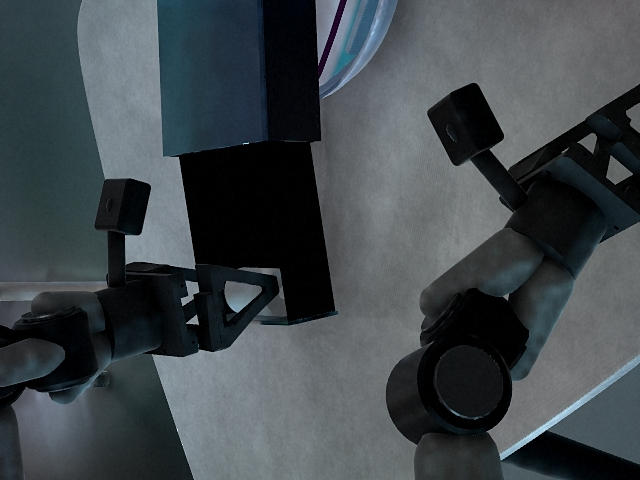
So how far away from us is the spot at [101, 324] in this picture? Use a full sentence.
Answer: The camera depth at the spot at [101, 324] is 182 centimeters.
What is the distance between the spot at [178, 36] and the spot at [464, 132], measured point to point? Use a full sentence.
Answer: A string stretched from the spot at [178, 36] to the spot at [464, 132] would measure 49 centimeters.
How far from the camera would you say the spot at [405, 370] is? Use a full sentence.
Answer: From the viewpoint of this photo, the spot at [405, 370] is 146 centimeters away.
